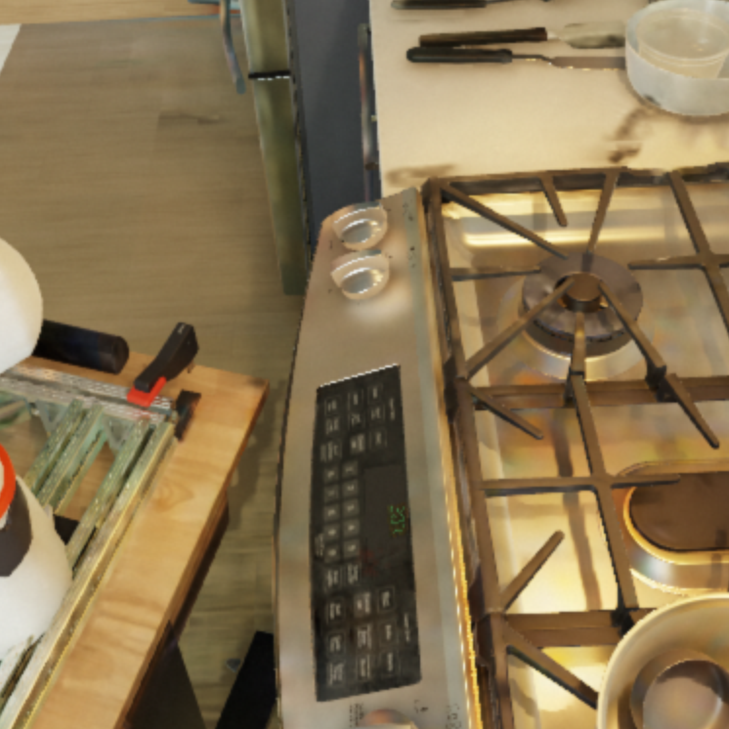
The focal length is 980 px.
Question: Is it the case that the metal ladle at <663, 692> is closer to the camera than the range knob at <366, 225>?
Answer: Yes.

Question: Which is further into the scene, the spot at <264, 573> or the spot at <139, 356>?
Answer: The spot at <264, 573>.

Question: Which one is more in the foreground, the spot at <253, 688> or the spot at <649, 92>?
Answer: The spot at <649, 92>.

